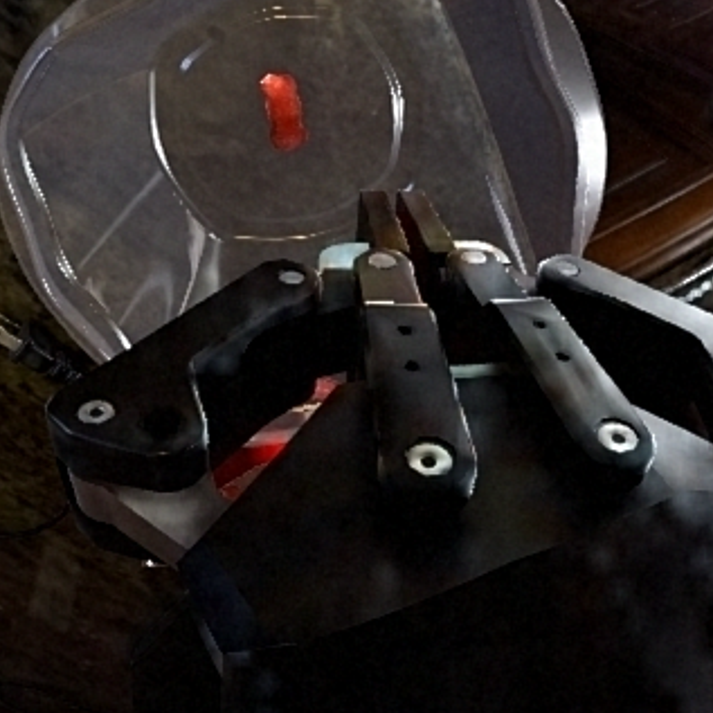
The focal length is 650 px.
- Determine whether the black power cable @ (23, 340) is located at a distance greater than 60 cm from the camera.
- No
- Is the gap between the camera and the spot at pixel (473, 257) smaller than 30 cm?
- Yes
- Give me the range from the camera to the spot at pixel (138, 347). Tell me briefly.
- 9.7 cm from the camera.
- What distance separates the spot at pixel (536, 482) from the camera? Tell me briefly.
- Estimated at 8.3 cm.
